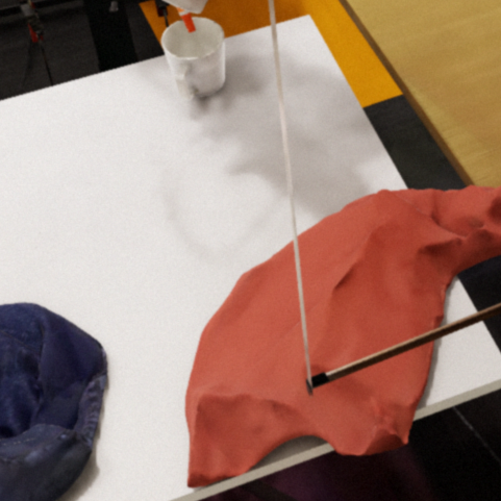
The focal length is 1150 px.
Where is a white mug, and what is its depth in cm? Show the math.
Position in the image: (205, 58)
Opposite edges: (168, 62), (223, 52)
Span in pixels = √((223 - 168)² + (62 - 52)²) = 56 px
Physical span ≈ 8.4 cm
Distance = focal length × physical span / span in pixels = 1150 × 8.4 / 56 = 172.5 cm
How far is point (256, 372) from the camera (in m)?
1.417
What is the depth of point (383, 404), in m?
1.410
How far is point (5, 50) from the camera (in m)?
2.934
